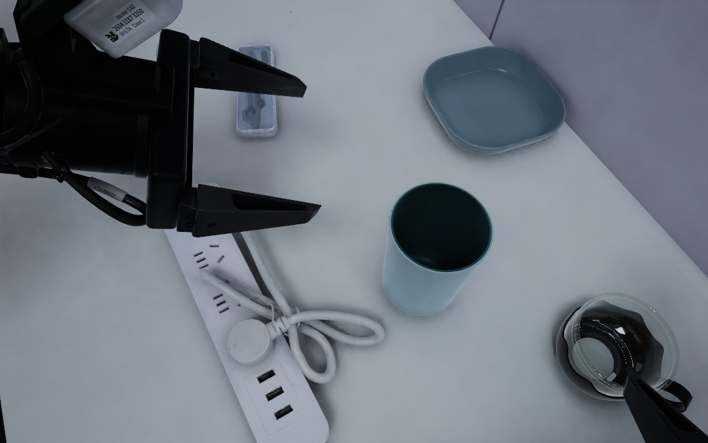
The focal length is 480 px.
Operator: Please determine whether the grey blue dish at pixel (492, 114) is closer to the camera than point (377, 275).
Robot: nope
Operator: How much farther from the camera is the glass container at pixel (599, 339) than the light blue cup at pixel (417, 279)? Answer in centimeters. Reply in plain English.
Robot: 6.6 cm more distance.
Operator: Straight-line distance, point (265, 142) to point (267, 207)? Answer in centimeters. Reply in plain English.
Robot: Roughly 23.5 cm in a straight line.
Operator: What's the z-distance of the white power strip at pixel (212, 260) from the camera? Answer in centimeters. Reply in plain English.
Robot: The white power strip at pixel (212, 260) sits about 38.8 cm away.
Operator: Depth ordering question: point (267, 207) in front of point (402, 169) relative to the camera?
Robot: yep
